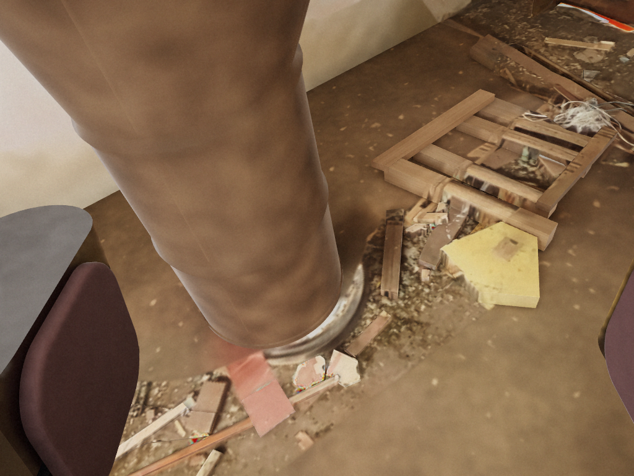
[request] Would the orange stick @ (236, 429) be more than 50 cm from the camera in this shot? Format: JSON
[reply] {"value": true}
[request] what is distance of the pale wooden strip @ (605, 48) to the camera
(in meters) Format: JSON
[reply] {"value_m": 1.636}
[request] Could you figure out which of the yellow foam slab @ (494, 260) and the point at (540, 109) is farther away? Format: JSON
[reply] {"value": "point at (540, 109)"}
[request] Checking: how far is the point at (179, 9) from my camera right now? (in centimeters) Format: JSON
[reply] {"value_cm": 43.3}
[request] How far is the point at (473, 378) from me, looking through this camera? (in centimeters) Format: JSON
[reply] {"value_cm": 96.5}
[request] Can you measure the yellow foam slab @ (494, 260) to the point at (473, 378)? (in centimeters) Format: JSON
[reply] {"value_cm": 28.8}
